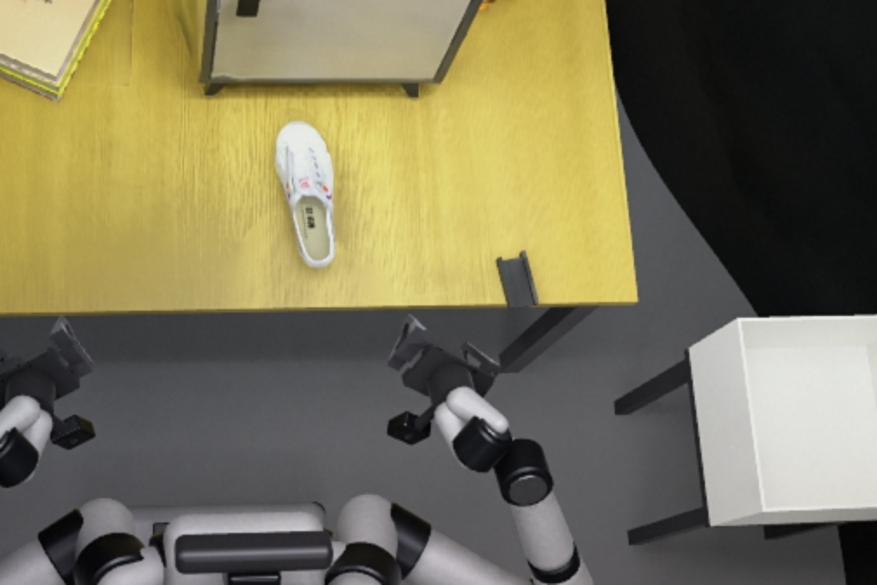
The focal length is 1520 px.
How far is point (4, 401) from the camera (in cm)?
183.0
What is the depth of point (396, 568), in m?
1.894
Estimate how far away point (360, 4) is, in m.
2.197
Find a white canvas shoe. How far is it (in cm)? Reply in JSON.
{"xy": [315, 207], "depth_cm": 251.8}
